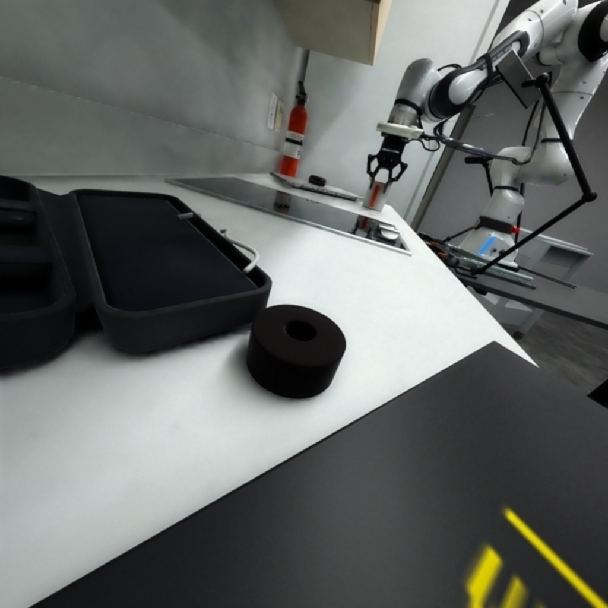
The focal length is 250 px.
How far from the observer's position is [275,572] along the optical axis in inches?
1.42

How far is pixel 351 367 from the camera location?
6.35 inches

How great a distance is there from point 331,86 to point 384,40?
0.267 m

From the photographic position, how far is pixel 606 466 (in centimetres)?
6.8

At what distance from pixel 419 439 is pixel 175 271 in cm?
15.4

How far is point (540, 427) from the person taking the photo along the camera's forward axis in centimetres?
7.5

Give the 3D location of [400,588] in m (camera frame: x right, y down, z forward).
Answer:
(0.015, 0.043, 0.038)

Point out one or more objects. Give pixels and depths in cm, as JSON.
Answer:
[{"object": "red fire extinguisher", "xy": [287, 168], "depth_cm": 125.1}, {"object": "open black case", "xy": [122, 244], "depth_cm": 17.0}, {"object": "grey rectangular slab", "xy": [352, 197], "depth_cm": 101.4}]

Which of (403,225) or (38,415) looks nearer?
(38,415)

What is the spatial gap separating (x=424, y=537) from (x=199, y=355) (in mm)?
125

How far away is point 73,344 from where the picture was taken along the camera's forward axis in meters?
0.126

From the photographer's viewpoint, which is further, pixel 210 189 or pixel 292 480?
pixel 210 189

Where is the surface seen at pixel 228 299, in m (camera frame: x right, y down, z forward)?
(-0.042, -0.002, 0.136)

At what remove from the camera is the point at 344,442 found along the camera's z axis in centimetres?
5.6

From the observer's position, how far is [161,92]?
0.501 meters

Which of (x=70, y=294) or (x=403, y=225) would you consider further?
(x=403, y=225)

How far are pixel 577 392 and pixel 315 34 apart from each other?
4.367 ft

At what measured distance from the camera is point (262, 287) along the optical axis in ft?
0.502
